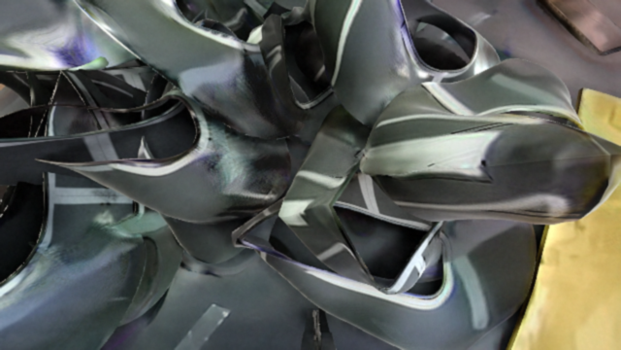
point (460, 13) camera depth:
13 in
depth offset point (320, 97) relative to point (122, 44):
4 in
more distant of point (169, 58) / point (506, 17):
Point (506, 17)
depth of point (591, 22):
13 in
depth of point (42, 201):
6 in
3D dist point (122, 44) to point (506, 17):
21 in
true distance point (42, 201) to point (591, 22):
29 in
point (169, 58)–point (320, 97) distance:
5 in
